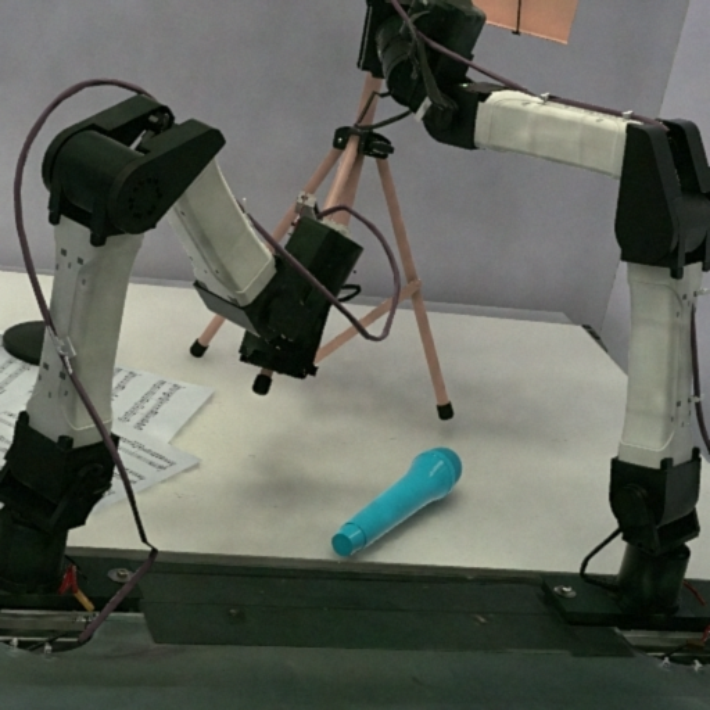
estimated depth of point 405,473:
2.3 metres
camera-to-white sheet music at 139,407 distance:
2.3 metres
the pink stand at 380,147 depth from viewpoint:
2.3 metres
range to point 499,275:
2.8 metres
